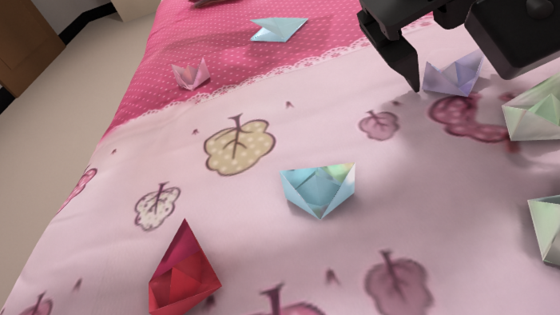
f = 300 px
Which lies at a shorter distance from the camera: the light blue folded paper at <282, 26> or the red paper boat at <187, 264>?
red paper boat

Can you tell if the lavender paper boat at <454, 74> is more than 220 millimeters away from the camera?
Yes

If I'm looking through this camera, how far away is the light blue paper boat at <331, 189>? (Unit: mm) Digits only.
224

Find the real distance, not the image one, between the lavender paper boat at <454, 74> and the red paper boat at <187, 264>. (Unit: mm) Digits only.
276

